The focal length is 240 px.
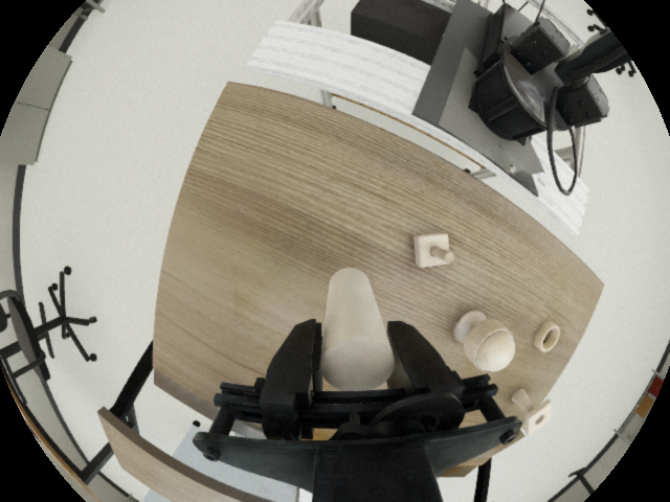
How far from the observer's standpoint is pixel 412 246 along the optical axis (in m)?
0.230

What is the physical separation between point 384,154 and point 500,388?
350 mm

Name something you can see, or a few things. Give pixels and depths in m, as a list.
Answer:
- wooden square plate (546, 406): 0.189 m
- tall thick wooden cylinder (351, 319): 0.097 m
- wooden egg cup (465, 332): 0.230 m
- light wooden ring (542, 332): 0.229 m
- wooden ball (489, 358): 0.170 m

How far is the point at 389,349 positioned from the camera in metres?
0.085

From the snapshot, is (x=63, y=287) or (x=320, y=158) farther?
(x=63, y=287)

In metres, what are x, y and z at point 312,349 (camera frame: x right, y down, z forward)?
(-0.009, 0.038, 0.087)

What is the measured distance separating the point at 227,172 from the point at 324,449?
24.7 cm

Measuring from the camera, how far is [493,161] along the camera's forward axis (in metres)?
0.218

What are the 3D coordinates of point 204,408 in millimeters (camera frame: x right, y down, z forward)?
(-200, 242, 282)

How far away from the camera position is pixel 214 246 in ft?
0.781

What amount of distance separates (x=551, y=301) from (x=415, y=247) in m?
0.226

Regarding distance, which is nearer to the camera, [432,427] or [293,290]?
[432,427]

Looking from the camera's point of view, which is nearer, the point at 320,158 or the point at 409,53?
the point at 320,158

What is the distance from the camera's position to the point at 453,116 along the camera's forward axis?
0.212 m

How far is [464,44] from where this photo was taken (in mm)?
194

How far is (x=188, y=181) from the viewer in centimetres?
22.8

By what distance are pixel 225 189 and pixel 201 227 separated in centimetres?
5.0

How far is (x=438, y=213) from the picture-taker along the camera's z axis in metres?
0.224
